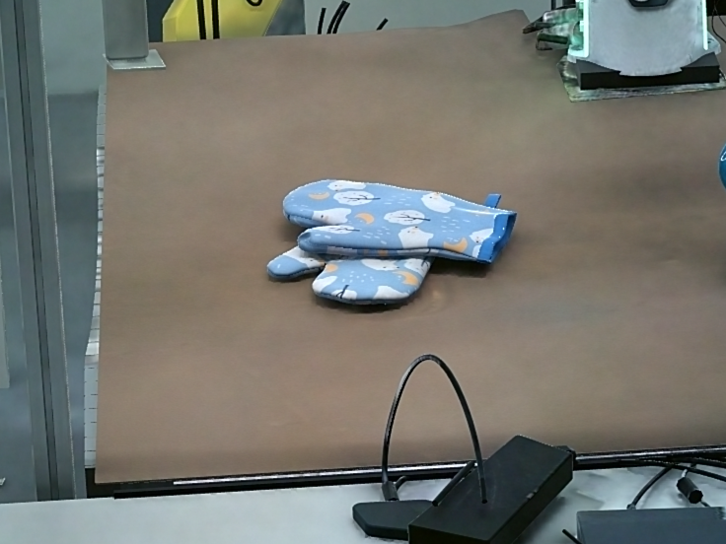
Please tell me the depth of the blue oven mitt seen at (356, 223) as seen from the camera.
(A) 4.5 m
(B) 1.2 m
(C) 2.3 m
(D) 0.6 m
A
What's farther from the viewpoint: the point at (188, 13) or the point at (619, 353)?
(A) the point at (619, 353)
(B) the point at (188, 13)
B
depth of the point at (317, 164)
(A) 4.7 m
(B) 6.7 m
A
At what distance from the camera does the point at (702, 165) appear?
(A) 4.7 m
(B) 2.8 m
A
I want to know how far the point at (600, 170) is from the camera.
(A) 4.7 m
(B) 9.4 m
A
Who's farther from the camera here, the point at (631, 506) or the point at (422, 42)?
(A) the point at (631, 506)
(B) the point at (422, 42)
B
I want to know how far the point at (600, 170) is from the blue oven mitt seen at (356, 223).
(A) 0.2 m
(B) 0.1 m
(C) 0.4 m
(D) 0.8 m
C
